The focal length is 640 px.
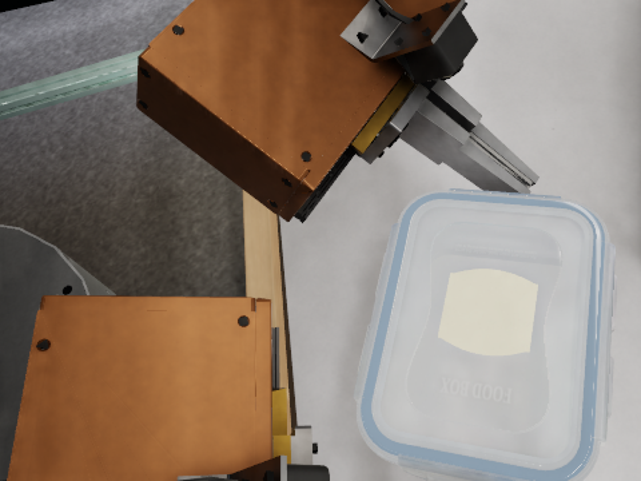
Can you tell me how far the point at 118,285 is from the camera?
3.830ft

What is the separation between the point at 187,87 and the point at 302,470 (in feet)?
0.472

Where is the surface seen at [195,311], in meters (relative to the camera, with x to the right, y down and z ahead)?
(-0.046, 0.026, 0.239)

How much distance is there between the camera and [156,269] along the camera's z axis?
1.164 metres

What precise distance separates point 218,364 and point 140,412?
0.099ft

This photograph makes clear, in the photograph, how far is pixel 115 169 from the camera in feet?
4.310

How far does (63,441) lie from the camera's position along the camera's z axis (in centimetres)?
21.2

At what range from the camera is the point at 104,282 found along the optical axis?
3.865ft

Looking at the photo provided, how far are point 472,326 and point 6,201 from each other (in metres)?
1.300

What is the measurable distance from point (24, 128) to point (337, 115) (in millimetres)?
1369

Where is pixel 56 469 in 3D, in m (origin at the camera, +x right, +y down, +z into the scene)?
(-0.084, 0.073, 0.208)

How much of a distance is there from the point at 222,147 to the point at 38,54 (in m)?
1.508

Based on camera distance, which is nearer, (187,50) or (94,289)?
(187,50)

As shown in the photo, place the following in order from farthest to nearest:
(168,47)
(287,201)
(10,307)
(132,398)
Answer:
(10,307)
(287,201)
(168,47)
(132,398)

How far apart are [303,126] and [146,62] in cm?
6.3

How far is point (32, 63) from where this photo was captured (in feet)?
5.100

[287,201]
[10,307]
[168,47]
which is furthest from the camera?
[10,307]

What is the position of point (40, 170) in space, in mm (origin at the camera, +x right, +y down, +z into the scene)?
(-582, -146, 1365)

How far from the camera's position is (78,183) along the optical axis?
131.9cm

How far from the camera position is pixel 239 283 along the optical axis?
43.48 inches

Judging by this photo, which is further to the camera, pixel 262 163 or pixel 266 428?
pixel 262 163

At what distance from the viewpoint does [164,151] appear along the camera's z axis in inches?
51.34
